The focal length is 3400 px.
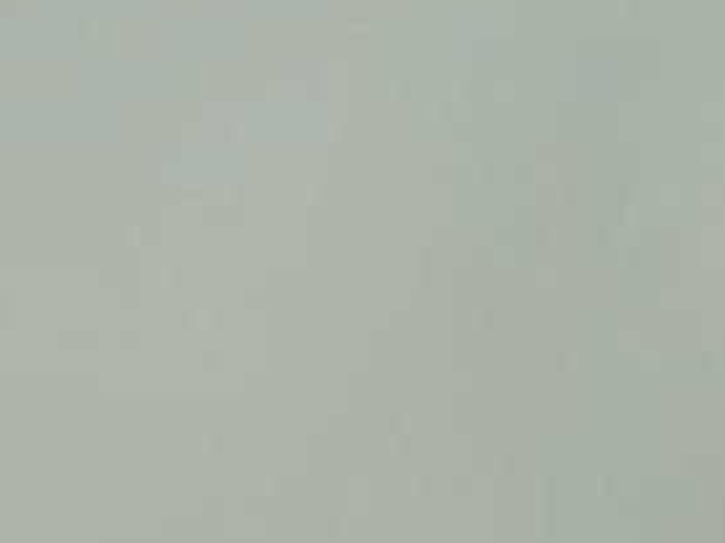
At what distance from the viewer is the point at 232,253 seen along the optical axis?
0.512 m

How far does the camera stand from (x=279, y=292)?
0.523 metres

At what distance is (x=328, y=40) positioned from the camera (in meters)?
0.510

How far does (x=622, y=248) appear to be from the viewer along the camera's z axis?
0.585 meters

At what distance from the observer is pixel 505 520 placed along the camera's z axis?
0.589 metres

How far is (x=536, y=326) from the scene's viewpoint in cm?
57.5

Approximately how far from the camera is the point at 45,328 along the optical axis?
488mm

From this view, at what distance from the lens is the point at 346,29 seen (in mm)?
512
